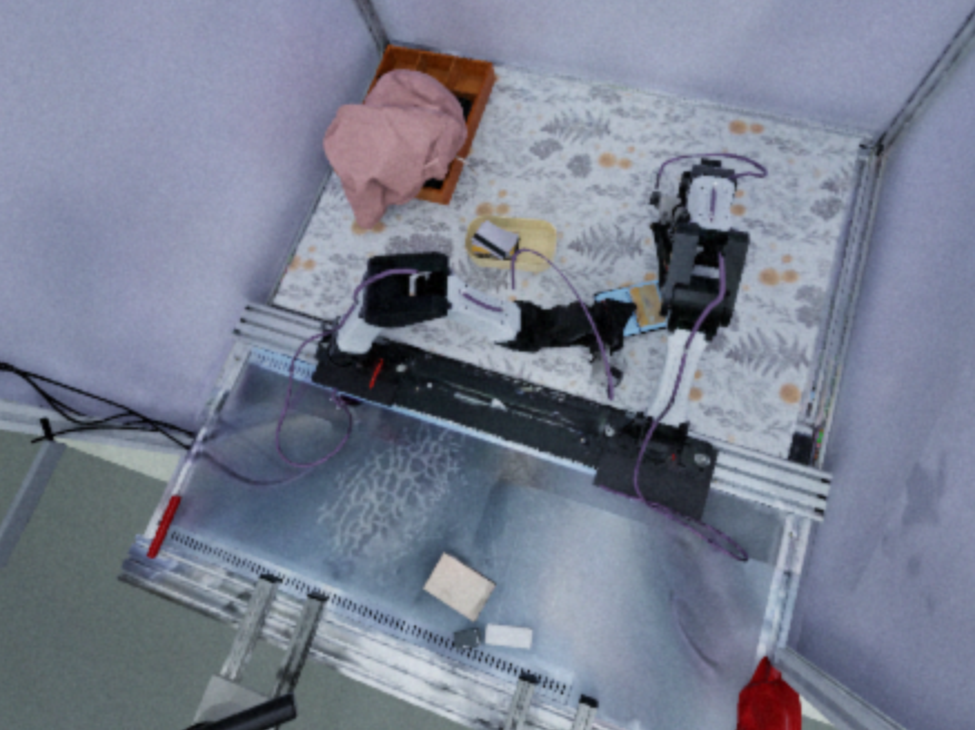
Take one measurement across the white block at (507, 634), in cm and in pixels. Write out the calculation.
Actual size ≈ 8.3 cm
Endpoints: (485, 632), (532, 638)
Size in the image = √((532 − 485)² + (638 − 632)²) = 47 px
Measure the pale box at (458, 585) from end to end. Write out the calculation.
Actual size ≈ 11.2 cm
Endpoints: (434, 570), (486, 603)
Size in the image = √((486 − 434)² + (603 − 570)²) = 62 px
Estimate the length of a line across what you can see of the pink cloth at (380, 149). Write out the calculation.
Actual size ≈ 29.8 cm
Endpoints: (336, 172), (462, 109)
Size in the image = √((462 − 336)² + (172 − 109)²) = 141 px
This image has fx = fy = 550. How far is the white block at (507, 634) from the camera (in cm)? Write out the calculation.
Depth = focal length × actual size ÷ size in the image = 550 × 8.3 ÷ 47 = 97.1 cm
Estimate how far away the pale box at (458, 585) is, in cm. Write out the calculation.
Depth = focal length × actual size ÷ size in the image = 550 × 11.2 ÷ 62 = 99.4 cm
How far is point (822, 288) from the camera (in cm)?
109.0
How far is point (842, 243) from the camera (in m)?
1.124
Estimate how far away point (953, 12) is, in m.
0.907
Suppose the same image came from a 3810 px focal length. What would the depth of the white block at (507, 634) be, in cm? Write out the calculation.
Depth = focal length × actual size ÷ size in the image = 3810 × 8.3 ÷ 47 = 672.8 cm
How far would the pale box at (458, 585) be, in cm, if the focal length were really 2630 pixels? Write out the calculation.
Depth = focal length × actual size ÷ size in the image = 2630 × 11.2 ÷ 62 = 475.1 cm
